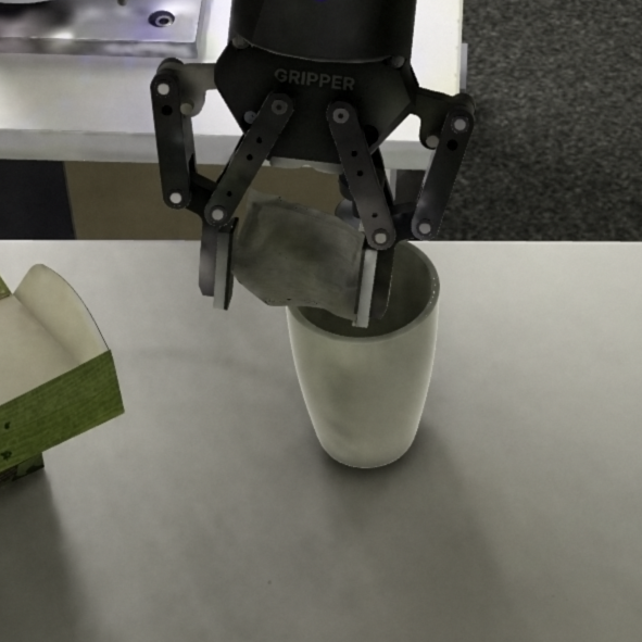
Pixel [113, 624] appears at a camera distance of 1.079 meters.
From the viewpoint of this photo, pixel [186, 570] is 1.099 meters away.
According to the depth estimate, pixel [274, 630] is 1.074 meters from the camera.
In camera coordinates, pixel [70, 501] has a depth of 1.130 meters.
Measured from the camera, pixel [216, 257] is 1.003 meters away.
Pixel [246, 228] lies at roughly 1.046 meters from the camera.
